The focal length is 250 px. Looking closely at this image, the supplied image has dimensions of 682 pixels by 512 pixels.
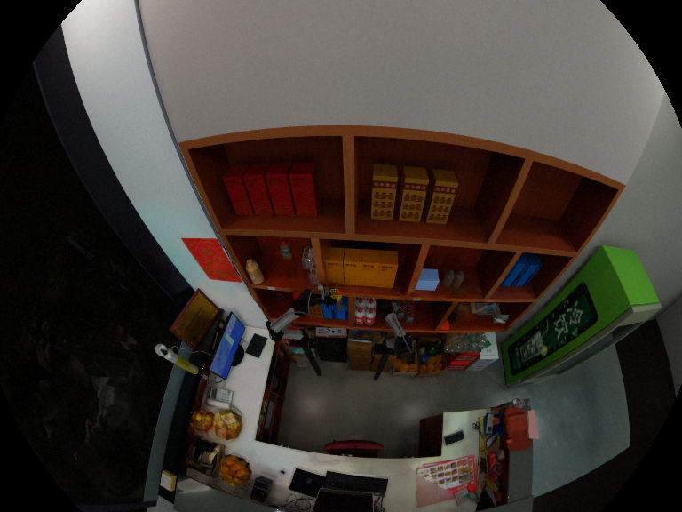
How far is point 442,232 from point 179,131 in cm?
119.0

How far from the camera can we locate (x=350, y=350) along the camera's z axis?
2137mm

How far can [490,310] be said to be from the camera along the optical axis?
1821 millimetres

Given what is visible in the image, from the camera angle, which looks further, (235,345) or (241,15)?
(235,345)

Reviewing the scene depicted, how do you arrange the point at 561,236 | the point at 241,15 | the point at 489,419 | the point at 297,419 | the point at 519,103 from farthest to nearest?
the point at 297,419 → the point at 489,419 → the point at 561,236 → the point at 519,103 → the point at 241,15

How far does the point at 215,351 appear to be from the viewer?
1.575 m

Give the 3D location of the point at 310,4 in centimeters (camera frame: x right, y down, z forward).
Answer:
(-8.1, -66.4, 42.3)

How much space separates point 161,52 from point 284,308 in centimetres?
184.7

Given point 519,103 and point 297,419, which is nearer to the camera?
point 519,103

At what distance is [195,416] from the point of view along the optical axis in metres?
1.404

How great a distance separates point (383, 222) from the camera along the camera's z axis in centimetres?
112.7

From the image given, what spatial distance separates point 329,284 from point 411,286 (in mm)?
485

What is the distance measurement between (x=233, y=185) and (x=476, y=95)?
1044 mm

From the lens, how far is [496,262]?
1.243 m

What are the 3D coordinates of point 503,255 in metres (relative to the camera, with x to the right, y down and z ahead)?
(0.886, -0.002, 1.174)

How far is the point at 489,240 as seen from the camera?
100.6cm

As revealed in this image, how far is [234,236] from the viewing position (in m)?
1.283
